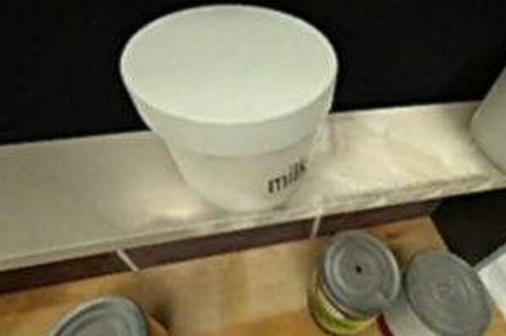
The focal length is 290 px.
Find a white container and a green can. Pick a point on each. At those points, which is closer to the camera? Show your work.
White container: at (224, 105), depth ≈ 6.2 cm
Green can: at (357, 293), depth ≈ 14.7 cm
Depths: 6.2 < 14.7
Closer to the camera: white container
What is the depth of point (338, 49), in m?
0.12
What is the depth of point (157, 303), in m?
0.19
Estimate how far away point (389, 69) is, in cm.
13.1
